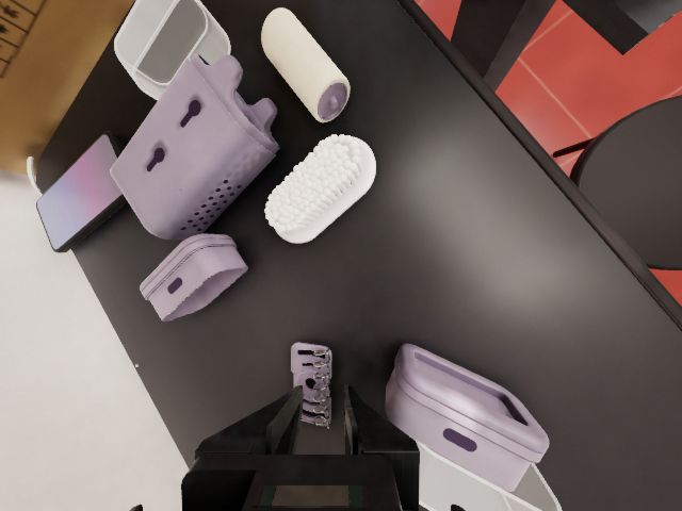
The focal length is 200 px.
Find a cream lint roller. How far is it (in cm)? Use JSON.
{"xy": [328, 88], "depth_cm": 12.3}
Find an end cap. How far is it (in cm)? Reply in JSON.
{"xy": [449, 402], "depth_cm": 10.1}
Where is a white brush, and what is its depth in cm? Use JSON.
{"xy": [340, 165], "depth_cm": 12.5}
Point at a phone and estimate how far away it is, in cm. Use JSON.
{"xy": [74, 197], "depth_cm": 21.6}
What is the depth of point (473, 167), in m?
0.129
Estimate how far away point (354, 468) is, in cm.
6.8
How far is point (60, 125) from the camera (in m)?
0.229
